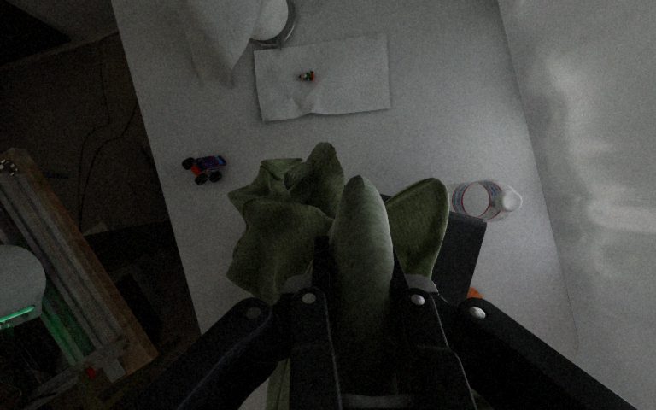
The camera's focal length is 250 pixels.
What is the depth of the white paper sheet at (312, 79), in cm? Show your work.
Real span ~ 27.7 cm
Edge pixels: (257, 86), (388, 70)
Apparent span = sqrt((388 - 257)**2 + (86 - 70)**2) = 132 px
Distance from the camera = focal length * real span / apparent span = 250 * 27.7 / 132 = 52.5 cm
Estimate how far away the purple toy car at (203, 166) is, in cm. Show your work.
Real span ~ 5.1 cm
Edge pixels: (203, 157), (205, 182)
Apparent span = sqrt((205 - 203)**2 + (182 - 157)**2) = 25 px
Distance from the camera = focal length * real span / apparent span = 250 * 5.1 / 25 = 51.0 cm
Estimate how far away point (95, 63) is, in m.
1.342
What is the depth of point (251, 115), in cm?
54.7
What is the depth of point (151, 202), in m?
1.353
